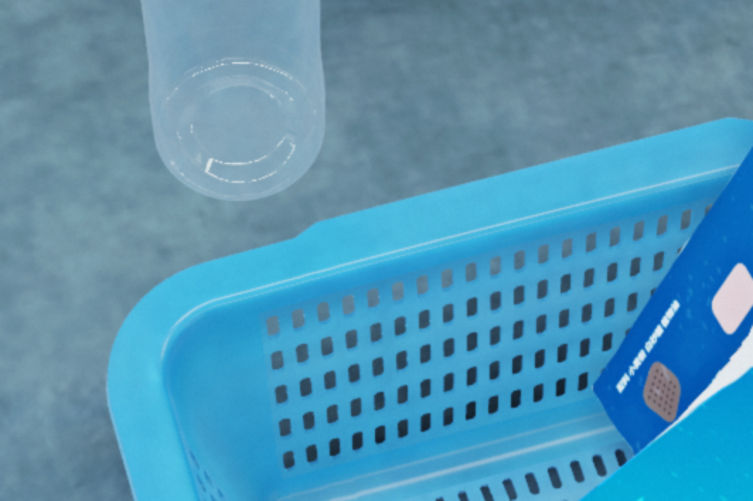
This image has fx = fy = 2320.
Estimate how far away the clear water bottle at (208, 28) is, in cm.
72.9
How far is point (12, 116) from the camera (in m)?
0.808
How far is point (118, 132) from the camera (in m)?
0.805
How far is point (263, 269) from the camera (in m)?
0.661
